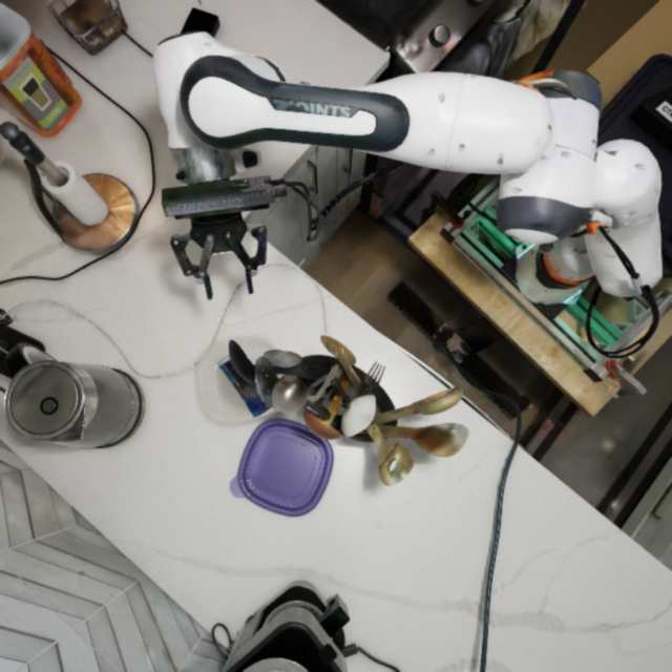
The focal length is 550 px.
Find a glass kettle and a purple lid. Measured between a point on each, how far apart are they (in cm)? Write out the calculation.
Glass kettle: pixel (34, 398), depth ≈ 84.5 cm
Purple lid: pixel (269, 481), depth ≈ 105.6 cm
Gap in the image plane ≈ 38.3 cm
Depth gap = 105.6 - 84.5 = 21.1 cm
Total distance = √(gap in the image plane² + depth gap²) = √(38.3² + 21.1²) = 43.7 cm
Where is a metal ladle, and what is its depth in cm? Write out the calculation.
Pixel: (289, 395)
Edge pixels: (273, 408), (304, 382)
Apparent size = √((304 - 273)² + (408 - 382)²) = 40 px
Physical size ≈ 6.1 cm
Distance = focal length × physical size / apparent size = 550 × 6.1 / 40 = 83.9 cm
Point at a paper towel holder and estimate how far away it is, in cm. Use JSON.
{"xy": [89, 213], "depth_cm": 107.5}
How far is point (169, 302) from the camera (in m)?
1.12
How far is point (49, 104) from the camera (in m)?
1.12
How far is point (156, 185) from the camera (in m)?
1.16
